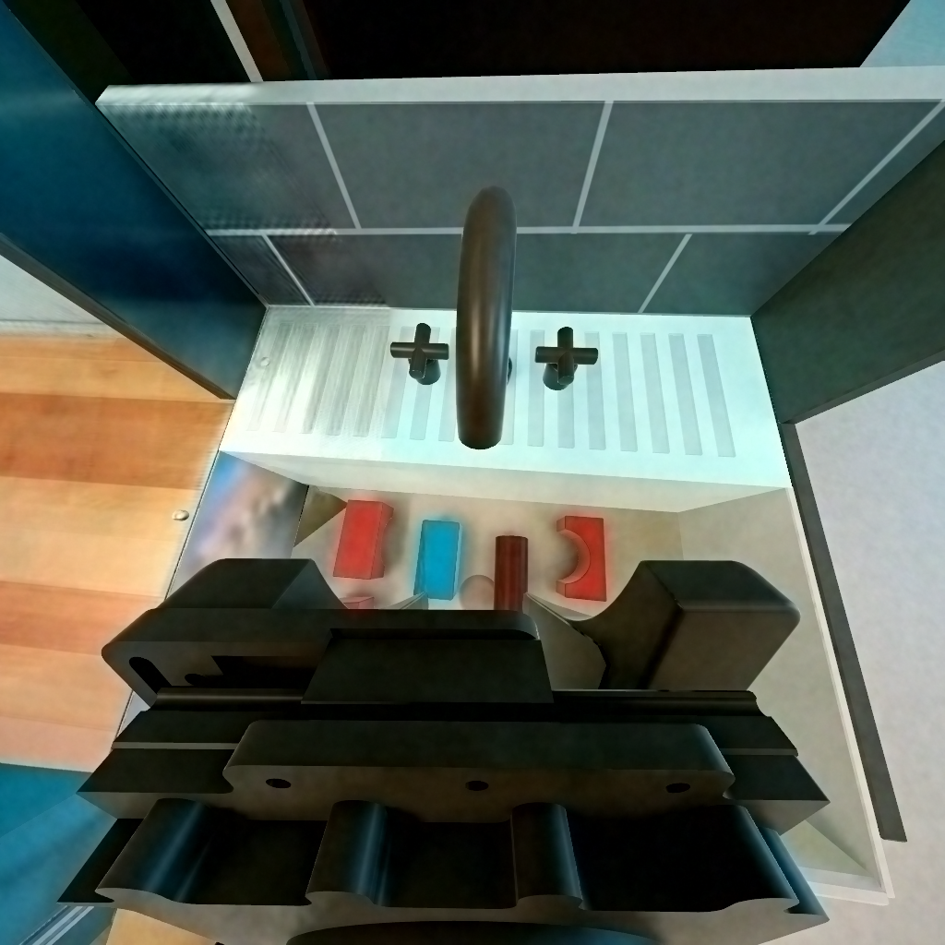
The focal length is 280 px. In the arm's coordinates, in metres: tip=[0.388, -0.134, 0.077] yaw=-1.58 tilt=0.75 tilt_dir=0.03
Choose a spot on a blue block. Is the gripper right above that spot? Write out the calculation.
Blue block: pixel (434, 568)
Where the gripper would land: (479, 584)
Error right in the picture ~ -0.033 m
Error up in the picture ~ 0.013 m
Picture right, in the arm's axes = (cos(yaw), sin(yaw)) = (cos(-1.58), sin(-1.58)) = (-0.009, -1.000)
Picture up, in the arm's axes = (-sin(yaw), cos(yaw)) = (1.000, -0.009)
Move = error right * picture right + error up * picture up = -0.033 * (-0.009, -1.000) + 0.013 * (1.000, -0.009) = (0.013, 0.033) m
Target = tip + move = (0.388, -0.134) + (0.013, 0.033) = (0.401, -0.101) m
Distance to move = sqrt(0.013**2 + 0.033**2) = 0.035 m
Lined up (within 0.02 m)? 0.035 >= 0.02, so no
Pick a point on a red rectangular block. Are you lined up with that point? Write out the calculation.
Red rectangular block: pixel (358, 532)
Where the gripper would land: (479, 584)
Error right in the picture ~ -0.094 m
Error up in the picture ~ 0.040 m
Picture right, in the arm's axes = (cos(yaw), sin(yaw)) = (cos(-1.58), sin(-1.58)) = (-0.009, -1.000)
Picture up, in the arm's axes = (-sin(yaw), cos(yaw)) = (1.000, -0.009)
Move = error right * picture right + error up * picture up = -0.094 * (-0.009, -1.000) + 0.040 * (1.000, -0.009) = (0.041, 0.094) m
Target = tip + move = (0.388, -0.134) + (0.041, 0.094) = (0.429, -0.040) m
Distance to move = sqrt(0.041**2 + 0.094**2) = 0.103 m
Lined up (within 0.02 m)? 0.103 >= 0.02, so no
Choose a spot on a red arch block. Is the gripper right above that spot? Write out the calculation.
Red arch block: pixel (575, 529)
Where the gripper would land: (479, 584)
Error right in the picture ~ 0.075 m
Error up in the picture ~ 0.043 m
Picture right, in the arm's axes = (cos(yaw), sin(yaw)) = (cos(-1.58), sin(-1.58)) = (-0.009, -1.000)
Picture up, in the arm's axes = (-sin(yaw), cos(yaw)) = (1.000, -0.009)
Move = error right * picture right + error up * picture up = 0.075 * (-0.009, -1.000) + 0.043 * (1.000, -0.009) = (0.042, -0.075) m
Target = tip + move = (0.388, -0.134) + (0.042, -0.075) = (0.430, -0.209) m
Distance to move = sqrt(0.042**2 + (-0.075)**2) = 0.086 m
Lined up (within 0.02 m)? 0.086 >= 0.02, so no
